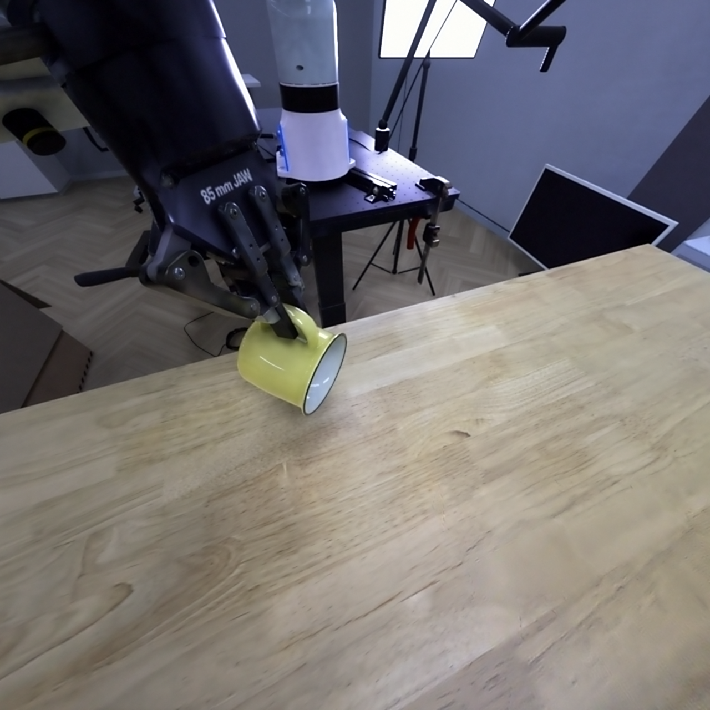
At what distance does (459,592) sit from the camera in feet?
0.72

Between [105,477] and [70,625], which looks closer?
[70,625]

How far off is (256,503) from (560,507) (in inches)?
12.74

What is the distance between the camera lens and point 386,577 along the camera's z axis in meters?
0.23

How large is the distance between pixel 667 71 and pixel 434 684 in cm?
211.7

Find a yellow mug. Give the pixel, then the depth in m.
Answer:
(299, 374), 0.224 m

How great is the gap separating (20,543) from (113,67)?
1.328 ft

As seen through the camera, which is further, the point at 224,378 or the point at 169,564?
the point at 224,378

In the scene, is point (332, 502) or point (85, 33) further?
point (332, 502)

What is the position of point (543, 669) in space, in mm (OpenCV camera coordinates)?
(150, 249, 193)

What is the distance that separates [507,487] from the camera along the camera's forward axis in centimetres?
27.0

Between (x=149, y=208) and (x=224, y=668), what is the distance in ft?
1.08

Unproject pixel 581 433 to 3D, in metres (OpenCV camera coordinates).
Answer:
(0.285, 0.099, 0.307)

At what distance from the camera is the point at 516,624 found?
20.7 cm

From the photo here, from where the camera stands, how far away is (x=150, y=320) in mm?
1388

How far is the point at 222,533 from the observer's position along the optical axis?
24.4 cm

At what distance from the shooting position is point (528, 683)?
0.19 metres

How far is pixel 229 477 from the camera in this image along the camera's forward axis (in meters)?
0.27
